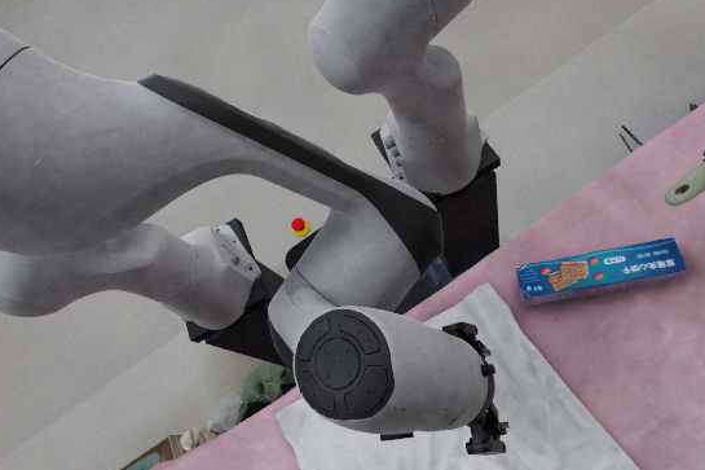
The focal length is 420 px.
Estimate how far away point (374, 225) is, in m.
0.320
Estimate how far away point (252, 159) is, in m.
0.266
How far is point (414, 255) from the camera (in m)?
0.332
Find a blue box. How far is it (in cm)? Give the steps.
Position in the image: (581, 273)
Edges: (597, 251), (605, 292)
Size in pixels = sqrt((605 - 597)^2 + (292 - 251)^2) = 42 px
True size: about 6.2 cm
Depth = focal length * true size / size in pixels = 420 * 6.2 / 42 = 62.0 cm
